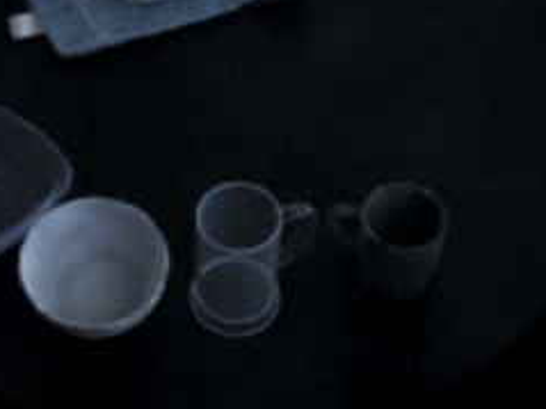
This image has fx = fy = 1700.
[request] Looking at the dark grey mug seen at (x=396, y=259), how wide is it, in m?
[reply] 0.11
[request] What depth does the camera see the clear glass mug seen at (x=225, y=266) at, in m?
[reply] 1.71
